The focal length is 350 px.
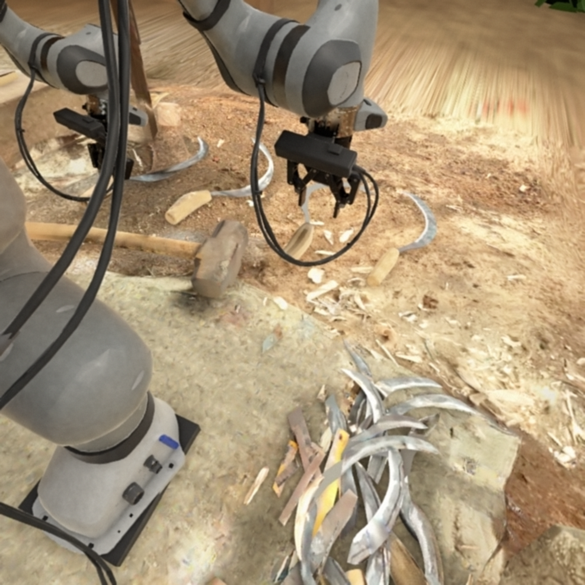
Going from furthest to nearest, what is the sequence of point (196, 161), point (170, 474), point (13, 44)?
point (196, 161) > point (13, 44) > point (170, 474)

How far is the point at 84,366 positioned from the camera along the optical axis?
246mm

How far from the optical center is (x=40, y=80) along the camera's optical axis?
0.74 m

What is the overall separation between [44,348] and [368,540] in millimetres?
470

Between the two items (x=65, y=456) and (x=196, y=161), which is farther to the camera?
(x=196, y=161)

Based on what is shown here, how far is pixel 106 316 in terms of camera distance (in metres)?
0.28

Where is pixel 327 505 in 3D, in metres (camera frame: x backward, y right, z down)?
(-0.531, 0.053, 0.320)

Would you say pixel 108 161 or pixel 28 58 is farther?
pixel 28 58

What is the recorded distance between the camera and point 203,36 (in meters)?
0.42

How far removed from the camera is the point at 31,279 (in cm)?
28.8

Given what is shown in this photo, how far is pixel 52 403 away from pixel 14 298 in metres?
0.09

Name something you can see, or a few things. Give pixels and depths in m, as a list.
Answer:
- sickle [390, 255]: 0.842 m

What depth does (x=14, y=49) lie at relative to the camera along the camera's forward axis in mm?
697

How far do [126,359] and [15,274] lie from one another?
0.390 feet

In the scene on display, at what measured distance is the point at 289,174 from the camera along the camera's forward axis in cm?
66.8

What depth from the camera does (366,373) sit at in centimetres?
68.2

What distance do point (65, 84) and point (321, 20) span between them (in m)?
0.57

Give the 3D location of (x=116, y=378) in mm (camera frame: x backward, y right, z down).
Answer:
(-261, -130, 64)
